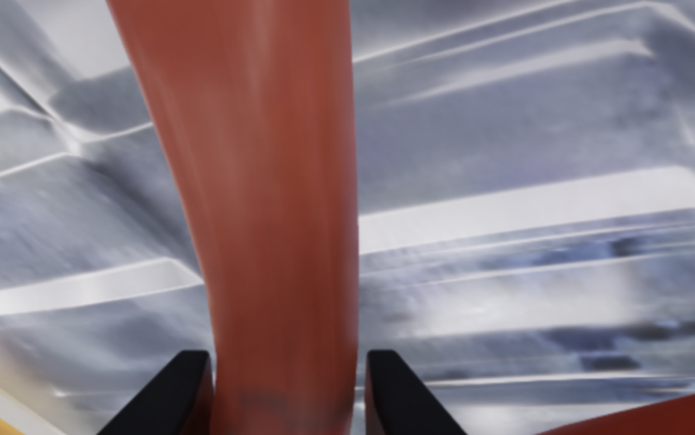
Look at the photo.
Input: Compute the depth difference, the surface at (535, 413) minus the surface at (649, 259). Report lengths in inches.
Output: Just about 2.8in.
Input: Compute the depth difference, the surface at (443, 324) minus the surface at (341, 359). Report lengths in inches.
Output: Just about 5.7in.
Input: Compute the depth difference, the surface at (173, 273) minus the surface at (203, 417). Report lengths in inches.
Output: Just about 5.5in.
Input: What's the distance from my viewpoint to the surface at (501, 92), in inches?
Output: Its depth is about 6.7in.
